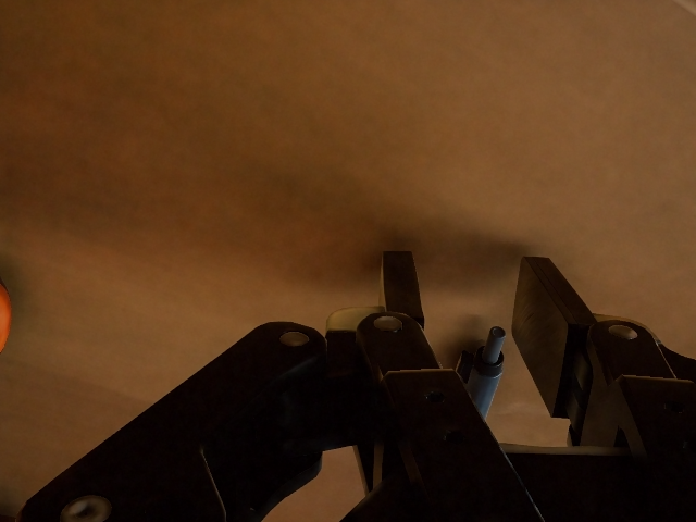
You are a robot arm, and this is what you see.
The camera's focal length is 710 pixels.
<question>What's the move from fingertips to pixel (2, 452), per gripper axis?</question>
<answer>14.3 cm left, 7.6 cm down and 4.0 cm forward in the gripper frame.</answer>
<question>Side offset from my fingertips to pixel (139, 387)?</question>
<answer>Roughly 8.9 cm left for pixel (139, 387).</answer>
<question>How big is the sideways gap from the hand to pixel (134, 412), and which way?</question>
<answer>Looks like 9.4 cm left.</answer>
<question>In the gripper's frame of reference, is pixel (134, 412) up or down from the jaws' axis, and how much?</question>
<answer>For the arm to point straight at pixel (134, 412), its up/down shift in the gripper's own frame is 5.4 cm down.</answer>
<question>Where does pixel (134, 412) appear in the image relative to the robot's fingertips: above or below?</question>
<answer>In the image, pixel (134, 412) is below the robot's fingertips.</answer>
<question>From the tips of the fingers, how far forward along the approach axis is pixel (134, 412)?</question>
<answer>Estimated 3.0 cm.</answer>
